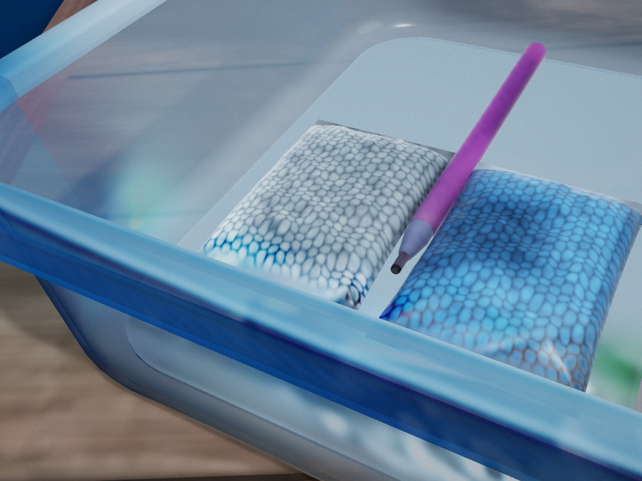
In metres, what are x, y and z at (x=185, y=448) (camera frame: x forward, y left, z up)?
(0.142, 0.028, -0.043)

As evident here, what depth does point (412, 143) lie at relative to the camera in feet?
0.671

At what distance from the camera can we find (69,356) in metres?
0.162

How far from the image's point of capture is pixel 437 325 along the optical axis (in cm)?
14.7

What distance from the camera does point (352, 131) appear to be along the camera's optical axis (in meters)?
0.198

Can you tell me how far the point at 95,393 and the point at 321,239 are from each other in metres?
0.062

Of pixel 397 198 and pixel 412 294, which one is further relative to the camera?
pixel 397 198

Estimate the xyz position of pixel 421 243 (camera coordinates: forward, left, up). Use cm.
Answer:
(17.2, -2.5, -0.1)

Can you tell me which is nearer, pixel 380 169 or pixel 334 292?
pixel 334 292

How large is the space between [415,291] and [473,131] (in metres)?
0.069

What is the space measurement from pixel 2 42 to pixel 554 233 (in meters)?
0.257

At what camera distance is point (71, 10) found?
0.996 ft

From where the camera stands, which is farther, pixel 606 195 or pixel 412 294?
pixel 606 195

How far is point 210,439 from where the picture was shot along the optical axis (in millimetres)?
144

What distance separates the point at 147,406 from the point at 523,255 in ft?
0.290

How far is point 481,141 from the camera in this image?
0.198m

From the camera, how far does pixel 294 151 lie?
193 mm

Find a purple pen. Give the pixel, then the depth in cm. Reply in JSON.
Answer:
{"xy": [491, 121], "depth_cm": 20.4}
